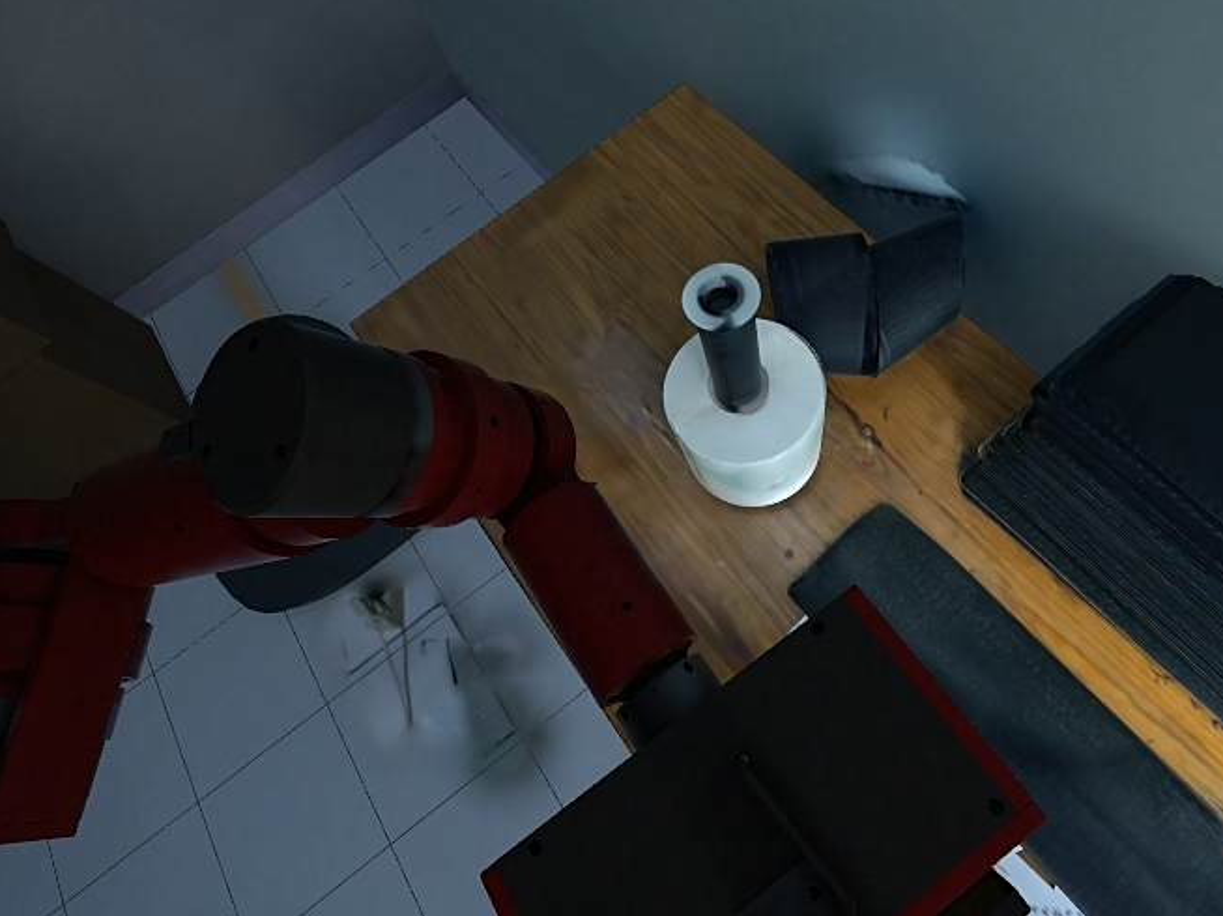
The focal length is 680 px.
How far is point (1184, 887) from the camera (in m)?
0.391
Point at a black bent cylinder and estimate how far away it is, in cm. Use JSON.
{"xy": [823, 307], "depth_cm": 46.1}
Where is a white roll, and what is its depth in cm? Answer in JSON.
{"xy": [784, 423], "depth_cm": 42.4}
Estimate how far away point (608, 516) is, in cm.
25.8
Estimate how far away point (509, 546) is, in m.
0.256
